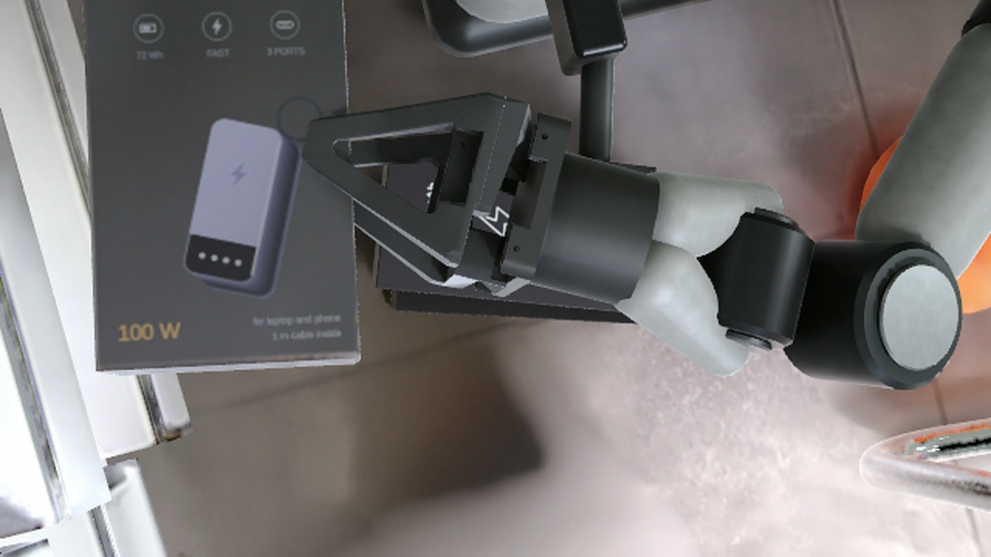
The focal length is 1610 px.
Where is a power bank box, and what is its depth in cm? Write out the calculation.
Position in the image: (195, 184)
Edge pixels: (90, 188), (328, 180)
Size in pixels = √((328 - 90)² + (188 - 180)²) = 238 px
Real size ≈ 9.0 cm
Depth = focal length · real size / size in pixels = 1610 · 9.0 / 238 = 60.9 cm
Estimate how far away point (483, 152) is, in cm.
61.4
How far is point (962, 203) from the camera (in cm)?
70.6
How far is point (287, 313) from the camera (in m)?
0.62
